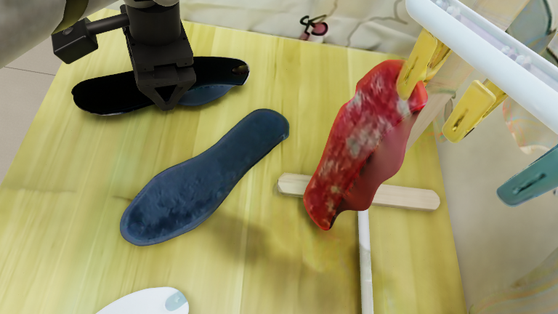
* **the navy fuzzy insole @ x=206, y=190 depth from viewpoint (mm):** 500
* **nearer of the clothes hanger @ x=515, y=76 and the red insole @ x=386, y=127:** clothes hanger
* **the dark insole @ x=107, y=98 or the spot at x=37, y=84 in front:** dark insole @ x=107, y=98
